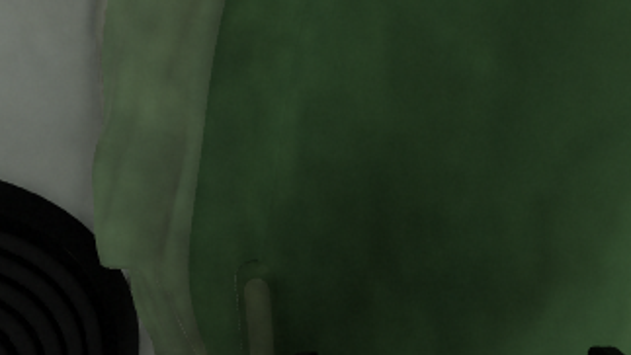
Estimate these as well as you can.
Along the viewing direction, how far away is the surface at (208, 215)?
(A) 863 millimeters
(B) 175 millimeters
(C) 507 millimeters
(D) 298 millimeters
B

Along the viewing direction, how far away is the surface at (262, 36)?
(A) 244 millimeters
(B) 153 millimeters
B

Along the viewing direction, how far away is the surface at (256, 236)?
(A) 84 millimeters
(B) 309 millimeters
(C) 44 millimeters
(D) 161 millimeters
D

